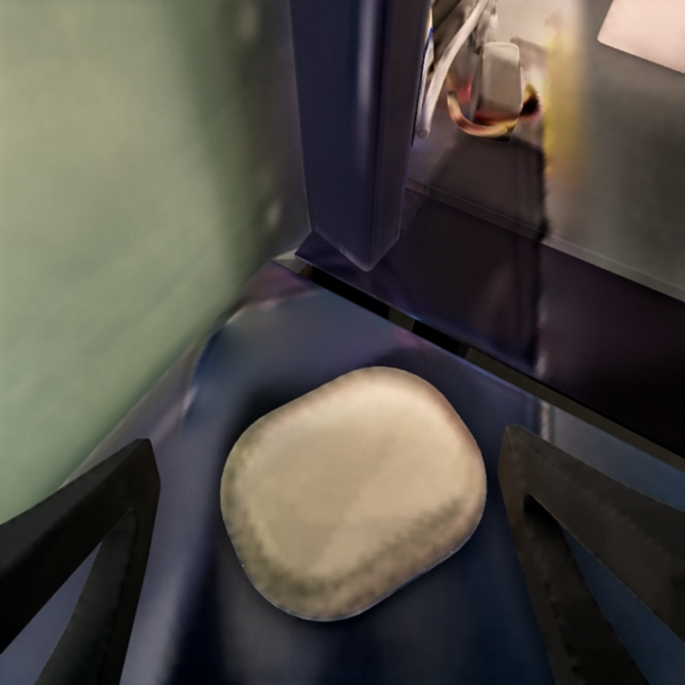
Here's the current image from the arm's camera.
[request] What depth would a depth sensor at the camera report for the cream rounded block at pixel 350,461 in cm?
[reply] Approximately 11.6 centimetres.
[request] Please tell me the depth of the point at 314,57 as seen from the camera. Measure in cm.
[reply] Approximately 13.0 centimetres.
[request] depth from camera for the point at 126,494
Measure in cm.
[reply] Approximately 9.7 centimetres.
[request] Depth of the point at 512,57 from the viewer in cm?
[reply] Approximately 19.8 centimetres.
